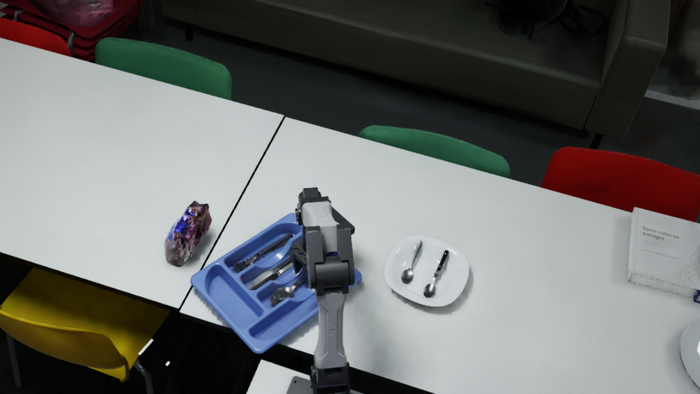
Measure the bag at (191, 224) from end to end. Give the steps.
Real size ≈ 18.3 cm
Edges: (168, 262), (205, 203)
Apparent size = √((205 - 168)² + (262 - 203)²) = 70 px
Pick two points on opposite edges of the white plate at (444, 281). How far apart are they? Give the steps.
Real size ≈ 21.3 cm
Edges: (390, 252), (463, 289)
Apparent size = √((463 - 390)² + (289 - 252)²) = 82 px
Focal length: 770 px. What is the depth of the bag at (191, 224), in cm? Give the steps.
Distance = focal length · real size / apparent size = 770 · 18.3 / 70 = 201.3 cm
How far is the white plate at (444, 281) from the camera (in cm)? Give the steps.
Distance = focal length · real size / apparent size = 770 · 21.3 / 82 = 200.0 cm
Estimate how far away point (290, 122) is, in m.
2.373
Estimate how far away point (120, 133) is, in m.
2.290
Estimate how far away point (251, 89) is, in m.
3.532
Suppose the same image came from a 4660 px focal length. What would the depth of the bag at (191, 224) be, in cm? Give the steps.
Distance = focal length · real size / apparent size = 4660 · 18.3 / 70 = 1218.3 cm
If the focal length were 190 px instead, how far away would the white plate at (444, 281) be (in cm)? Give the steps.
Distance = focal length · real size / apparent size = 190 · 21.3 / 82 = 49.4 cm
